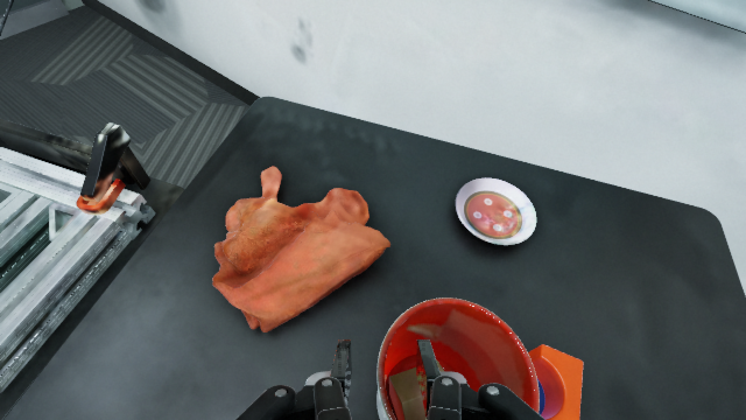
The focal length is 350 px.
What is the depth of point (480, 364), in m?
0.249
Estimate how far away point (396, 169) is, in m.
0.430
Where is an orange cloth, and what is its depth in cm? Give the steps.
Pixel: (271, 287)
Opposite edges: (225, 297), (349, 190)
Apparent size = √((349 - 225)² + (297 - 190)²) = 164 px
Actual size ≈ 15.4 cm
Depth = focal length × actual size / apparent size = 350 × 15.4 / 164 = 32.9 cm
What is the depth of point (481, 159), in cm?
45.0
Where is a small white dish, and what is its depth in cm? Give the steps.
Pixel: (493, 217)
Opposite edges: (456, 211), (535, 211)
Apparent size = 535 - 456 = 79 px
Actual size ≈ 8.7 cm
Depth = focal length × actual size / apparent size = 350 × 8.7 / 79 = 38.5 cm
